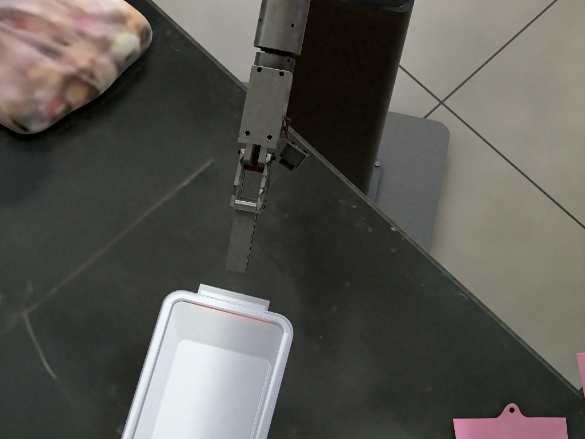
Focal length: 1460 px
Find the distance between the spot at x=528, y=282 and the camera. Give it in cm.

259 centimeters.

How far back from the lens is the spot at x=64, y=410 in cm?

159 centimeters.

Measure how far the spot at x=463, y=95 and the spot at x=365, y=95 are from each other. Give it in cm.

71 centimeters.

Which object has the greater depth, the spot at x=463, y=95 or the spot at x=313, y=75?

The spot at x=463, y=95.

